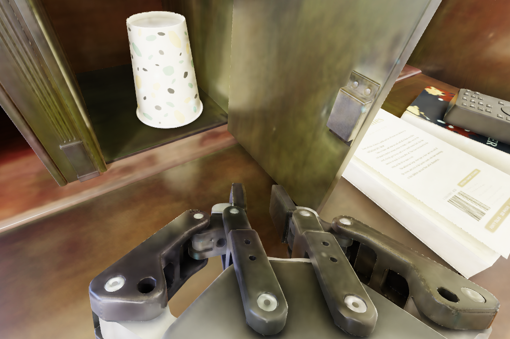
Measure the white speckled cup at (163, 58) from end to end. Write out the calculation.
Physical span ≈ 13.4 cm
Endpoints: (158, 11), (171, 128)
Apparent span = √((171 − 158)² + (128 − 11)²) = 118 px
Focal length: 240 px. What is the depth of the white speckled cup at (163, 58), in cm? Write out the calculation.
Depth = focal length × physical span / apparent span = 240 × 13.4 / 118 = 27.3 cm
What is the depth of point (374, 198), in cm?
23.7
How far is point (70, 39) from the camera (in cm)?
36.2
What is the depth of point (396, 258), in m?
0.096
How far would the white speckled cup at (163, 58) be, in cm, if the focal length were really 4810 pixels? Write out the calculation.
Depth = focal length × physical span / apparent span = 4810 × 13.4 / 118 = 546.2 cm
